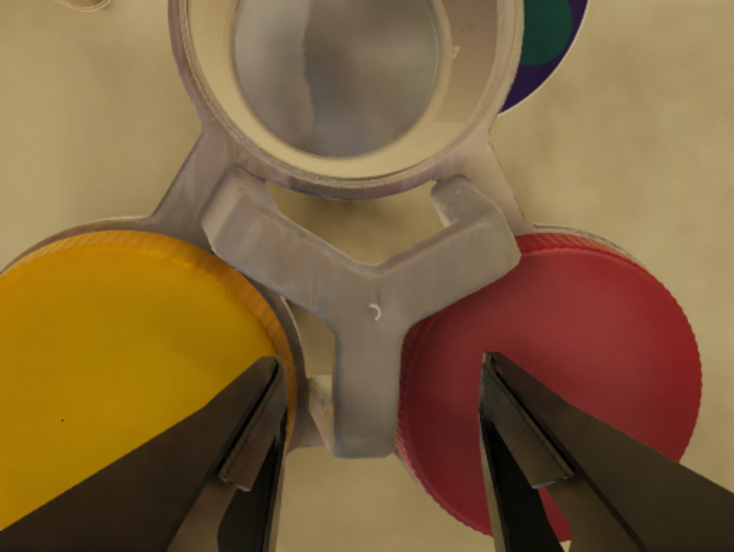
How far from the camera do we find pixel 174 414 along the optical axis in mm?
174

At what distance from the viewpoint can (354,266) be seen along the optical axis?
0.137 m

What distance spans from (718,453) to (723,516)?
0.844 feet

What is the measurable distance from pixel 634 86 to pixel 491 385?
18.9cm

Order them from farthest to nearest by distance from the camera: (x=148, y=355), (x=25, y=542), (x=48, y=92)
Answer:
(x=48, y=92) > (x=148, y=355) > (x=25, y=542)

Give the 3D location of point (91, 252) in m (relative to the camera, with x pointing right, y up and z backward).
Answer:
(-0.069, 0.006, -0.165)

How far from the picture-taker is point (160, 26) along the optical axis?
24.2cm

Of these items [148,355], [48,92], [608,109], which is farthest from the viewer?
[608,109]

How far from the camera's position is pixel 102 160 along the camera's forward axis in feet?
0.813

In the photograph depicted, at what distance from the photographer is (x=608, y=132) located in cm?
26.7

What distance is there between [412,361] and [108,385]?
0.080 m

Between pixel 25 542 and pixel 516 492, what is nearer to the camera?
pixel 25 542

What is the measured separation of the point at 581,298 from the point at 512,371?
0.210 ft

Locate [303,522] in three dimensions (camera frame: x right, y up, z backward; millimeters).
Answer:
(-27, -105, -283)

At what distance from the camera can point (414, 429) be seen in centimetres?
18.5

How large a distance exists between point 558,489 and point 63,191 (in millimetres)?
217

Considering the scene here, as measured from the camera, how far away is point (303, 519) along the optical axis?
0.282 metres

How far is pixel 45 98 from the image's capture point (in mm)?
242

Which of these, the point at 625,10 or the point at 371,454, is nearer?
the point at 371,454

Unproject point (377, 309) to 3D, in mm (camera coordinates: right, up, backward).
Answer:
(2, -7, -138)

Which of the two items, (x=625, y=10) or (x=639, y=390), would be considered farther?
(x=625, y=10)

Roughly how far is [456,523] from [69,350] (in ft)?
0.625

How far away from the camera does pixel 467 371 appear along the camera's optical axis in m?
0.183
